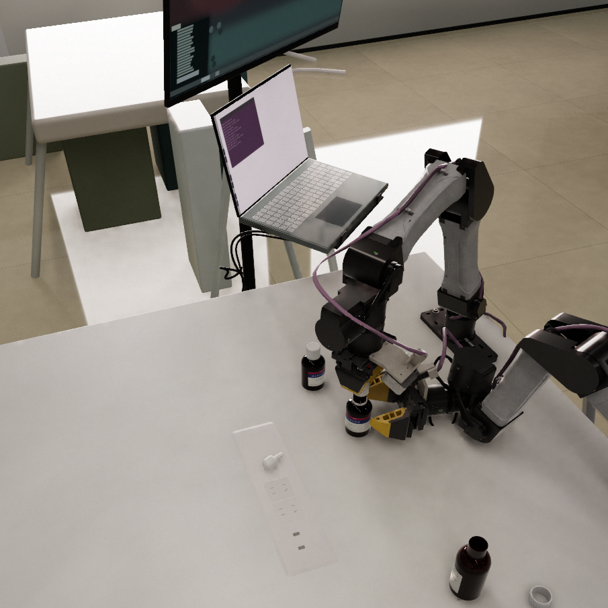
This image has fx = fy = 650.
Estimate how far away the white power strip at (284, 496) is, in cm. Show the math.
Real span ≈ 8.6 cm
Endpoints: (259, 506), (305, 489)
Apparent span = √((305 - 259)² + (506 - 489)²) = 49 px
Distance from the camera = focal length · real span / apparent span = 650 · 8.6 / 49 = 114.1 cm
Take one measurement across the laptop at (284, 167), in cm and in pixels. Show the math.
Real span ≈ 38.8 cm
Endpoints: (230, 101), (341, 236)
Apparent span = √((341 - 230)² + (236 - 101)²) = 175 px
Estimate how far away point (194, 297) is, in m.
2.861
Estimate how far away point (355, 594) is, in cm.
97.9
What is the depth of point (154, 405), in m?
1.305
